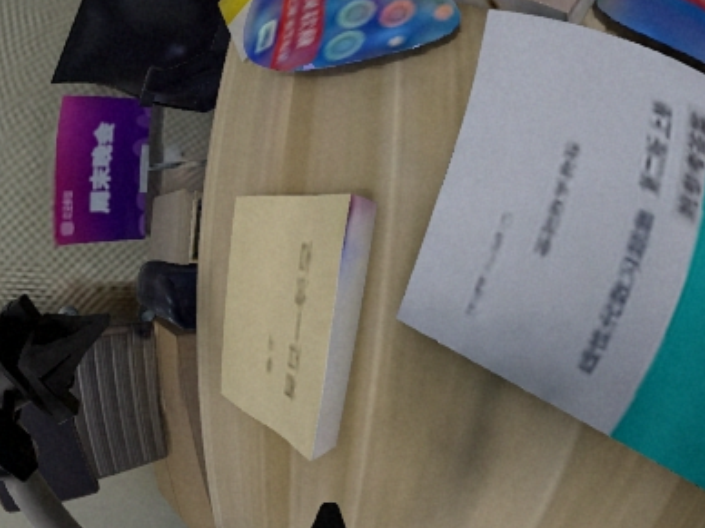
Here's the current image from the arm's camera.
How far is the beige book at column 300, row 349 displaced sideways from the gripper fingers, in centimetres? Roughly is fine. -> 2 centimetres left
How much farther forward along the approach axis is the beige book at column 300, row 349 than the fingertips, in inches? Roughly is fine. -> 6 inches
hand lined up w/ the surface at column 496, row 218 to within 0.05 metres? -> no
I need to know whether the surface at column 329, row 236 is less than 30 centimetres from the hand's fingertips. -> yes
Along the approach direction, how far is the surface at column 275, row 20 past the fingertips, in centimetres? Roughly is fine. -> 23 centimetres
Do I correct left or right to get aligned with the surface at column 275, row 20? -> left
